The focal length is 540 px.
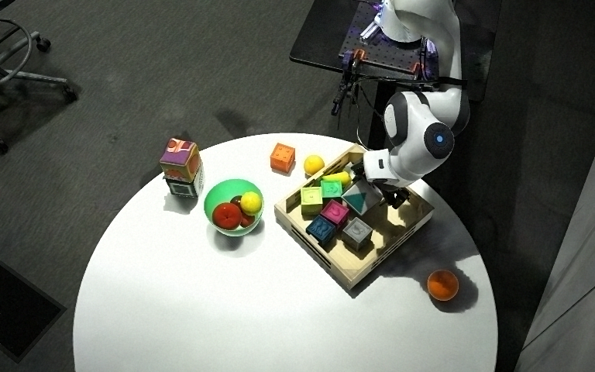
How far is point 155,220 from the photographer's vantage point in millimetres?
1431

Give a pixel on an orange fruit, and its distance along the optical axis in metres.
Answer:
(447,287), 1.257 metres

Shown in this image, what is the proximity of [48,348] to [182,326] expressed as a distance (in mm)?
985

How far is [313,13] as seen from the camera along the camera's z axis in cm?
179.9

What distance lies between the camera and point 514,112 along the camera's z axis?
8.576 ft

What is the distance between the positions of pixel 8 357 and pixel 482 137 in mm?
2151

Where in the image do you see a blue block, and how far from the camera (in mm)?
[322,232], 1347 mm

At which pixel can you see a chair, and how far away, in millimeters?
(25, 75), 2545 millimeters

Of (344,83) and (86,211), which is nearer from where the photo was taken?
(344,83)

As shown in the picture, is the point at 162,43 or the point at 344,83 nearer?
the point at 344,83

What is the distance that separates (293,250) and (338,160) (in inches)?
10.91

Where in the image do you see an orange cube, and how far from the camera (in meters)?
(283, 160), 1.469 meters

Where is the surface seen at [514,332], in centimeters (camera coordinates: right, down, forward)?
(80.1, 54.3, 201.4)

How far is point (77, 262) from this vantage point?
2.170 metres

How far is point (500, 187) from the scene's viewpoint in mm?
2373

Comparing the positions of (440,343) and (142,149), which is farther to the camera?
(142,149)

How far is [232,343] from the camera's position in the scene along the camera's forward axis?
4.105 feet

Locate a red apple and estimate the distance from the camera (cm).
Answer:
(221, 219), 132.9 cm

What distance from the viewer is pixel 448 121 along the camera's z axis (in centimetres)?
114.3

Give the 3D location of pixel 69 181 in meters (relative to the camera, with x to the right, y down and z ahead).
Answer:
(-1.000, -0.019, 2.386)

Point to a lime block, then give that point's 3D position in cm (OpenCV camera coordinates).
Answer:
(313, 208), at (4.1, 5.7, 140.9)

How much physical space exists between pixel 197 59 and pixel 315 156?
156.3 centimetres

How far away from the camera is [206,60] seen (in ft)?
9.221
